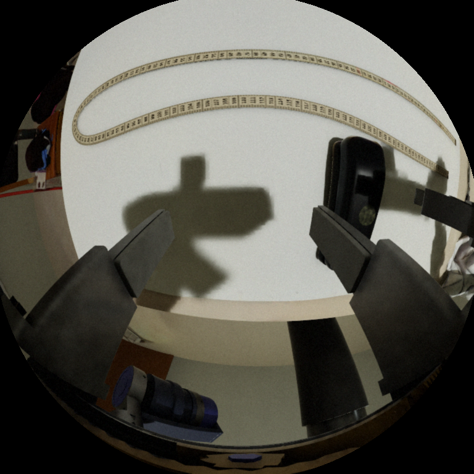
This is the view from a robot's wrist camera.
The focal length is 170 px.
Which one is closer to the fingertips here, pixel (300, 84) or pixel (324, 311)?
pixel (300, 84)

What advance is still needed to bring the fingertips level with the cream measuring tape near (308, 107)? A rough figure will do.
~11cm

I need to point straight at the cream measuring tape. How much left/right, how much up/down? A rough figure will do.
8cm right, 10cm up

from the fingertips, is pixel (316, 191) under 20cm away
yes

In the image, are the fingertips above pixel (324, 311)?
yes

